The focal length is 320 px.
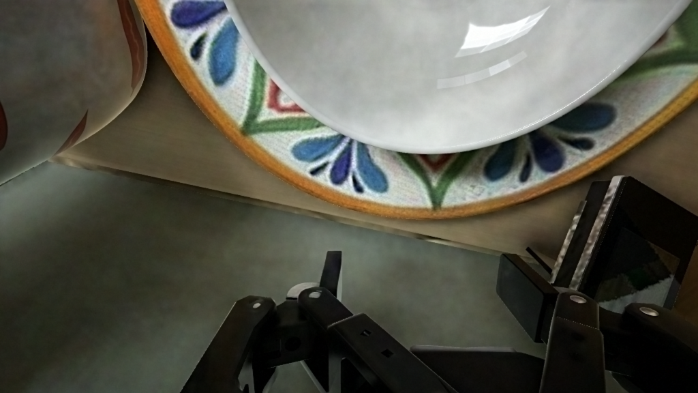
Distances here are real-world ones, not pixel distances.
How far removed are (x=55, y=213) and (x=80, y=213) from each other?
0.014 metres

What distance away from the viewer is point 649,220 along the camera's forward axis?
0.174 metres

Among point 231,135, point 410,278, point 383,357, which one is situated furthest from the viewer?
point 410,278

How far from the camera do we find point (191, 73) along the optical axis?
16.7 cm

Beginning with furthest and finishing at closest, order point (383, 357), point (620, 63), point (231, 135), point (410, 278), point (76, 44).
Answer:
point (410, 278) → point (231, 135) → point (76, 44) → point (620, 63) → point (383, 357)

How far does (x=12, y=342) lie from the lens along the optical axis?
14.6 cm

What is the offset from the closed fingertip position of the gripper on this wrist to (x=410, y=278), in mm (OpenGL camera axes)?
(6, -20, -48)

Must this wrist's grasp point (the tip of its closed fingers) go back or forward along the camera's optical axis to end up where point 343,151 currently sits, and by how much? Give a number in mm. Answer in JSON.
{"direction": "forward", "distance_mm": 21}

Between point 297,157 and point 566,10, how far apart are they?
0.139m

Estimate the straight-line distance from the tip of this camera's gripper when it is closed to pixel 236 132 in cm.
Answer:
12.2

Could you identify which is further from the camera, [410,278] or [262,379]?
[410,278]

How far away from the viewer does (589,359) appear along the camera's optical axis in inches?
3.05

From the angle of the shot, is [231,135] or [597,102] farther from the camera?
[231,135]

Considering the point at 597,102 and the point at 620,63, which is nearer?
the point at 620,63

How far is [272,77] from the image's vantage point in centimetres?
12.0

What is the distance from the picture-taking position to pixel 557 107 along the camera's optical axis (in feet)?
0.374

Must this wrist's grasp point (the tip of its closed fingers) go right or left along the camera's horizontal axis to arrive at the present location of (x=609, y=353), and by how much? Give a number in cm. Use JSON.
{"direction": "right", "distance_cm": 5.1}

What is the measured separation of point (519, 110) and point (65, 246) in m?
0.248

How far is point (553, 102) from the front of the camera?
0.116 m

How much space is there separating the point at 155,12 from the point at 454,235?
0.707 feet

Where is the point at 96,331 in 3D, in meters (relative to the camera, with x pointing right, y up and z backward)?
(-0.121, -0.065, -0.156)

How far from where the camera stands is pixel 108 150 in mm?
227

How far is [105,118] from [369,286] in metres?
0.173

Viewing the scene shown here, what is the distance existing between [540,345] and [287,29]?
214 mm

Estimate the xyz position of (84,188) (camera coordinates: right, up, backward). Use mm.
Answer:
(-187, 6, -229)

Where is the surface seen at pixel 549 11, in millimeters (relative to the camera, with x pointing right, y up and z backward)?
(77, 71, -125)

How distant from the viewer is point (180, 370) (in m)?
0.148
